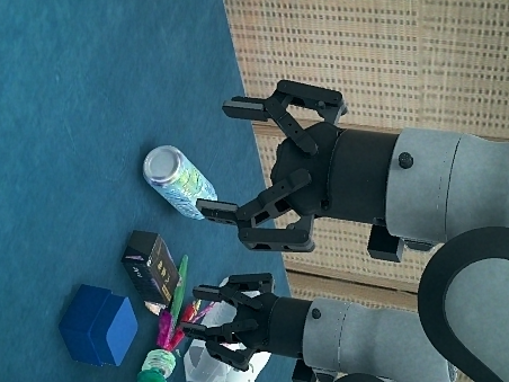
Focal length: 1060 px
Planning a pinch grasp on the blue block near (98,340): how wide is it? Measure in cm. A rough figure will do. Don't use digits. Nine centimetres.
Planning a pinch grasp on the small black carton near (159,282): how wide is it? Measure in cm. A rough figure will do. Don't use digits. Six centimetres.
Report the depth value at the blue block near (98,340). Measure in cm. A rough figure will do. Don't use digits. One hundred nineteen centimetres.
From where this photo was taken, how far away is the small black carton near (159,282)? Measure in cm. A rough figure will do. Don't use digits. One hundred thirty-five centimetres.
